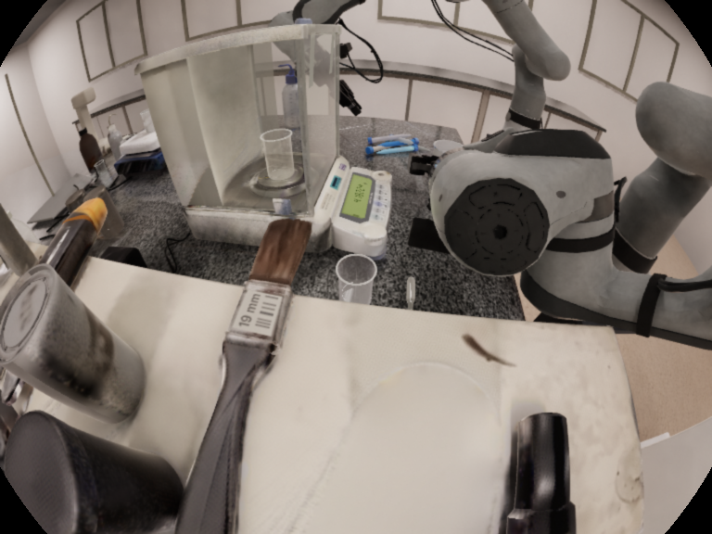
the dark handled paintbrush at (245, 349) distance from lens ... 3.8 in
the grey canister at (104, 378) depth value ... 2.5 in
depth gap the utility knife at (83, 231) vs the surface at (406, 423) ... 1.4 in
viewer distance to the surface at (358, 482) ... 2.9 in
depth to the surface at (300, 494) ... 2.7 in
